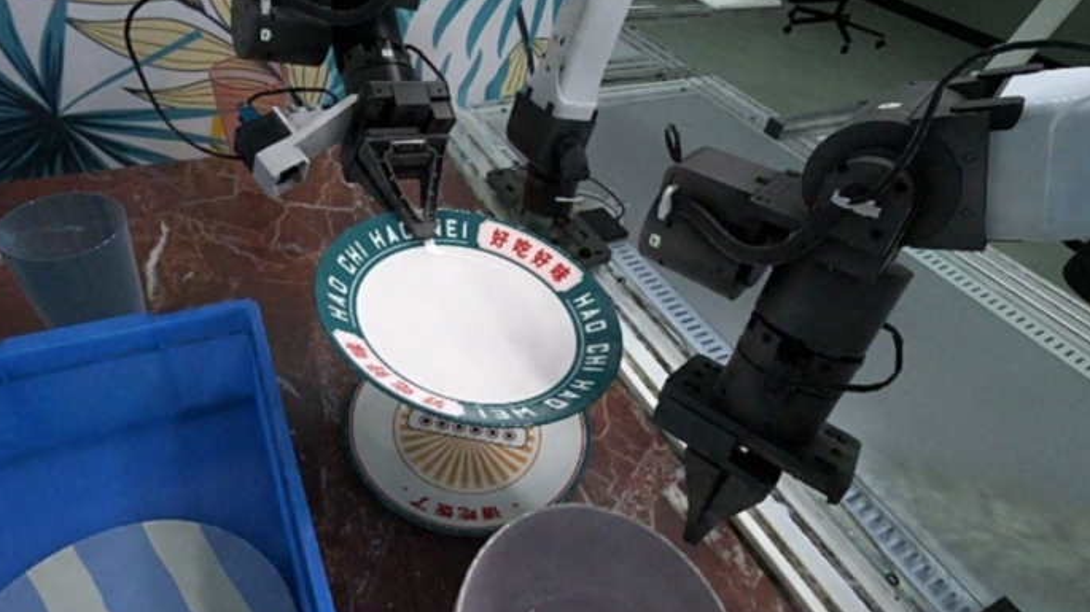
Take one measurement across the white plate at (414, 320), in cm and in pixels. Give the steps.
Real size ~ 19.6 cm
Edge pixels: (318, 268), (618, 368)
Size in the image = sqrt((618 - 318)**2 + (368 - 268)**2) = 316 px
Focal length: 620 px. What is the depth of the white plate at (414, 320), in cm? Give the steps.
Distance = focal length * real size / size in the image = 620 * 19.6 / 316 = 38.5 cm
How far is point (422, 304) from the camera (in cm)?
40.8
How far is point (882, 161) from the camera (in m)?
0.24
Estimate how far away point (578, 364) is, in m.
0.39
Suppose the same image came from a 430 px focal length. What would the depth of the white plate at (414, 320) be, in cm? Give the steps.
Distance = focal length * real size / size in the image = 430 * 19.6 / 316 = 26.7 cm
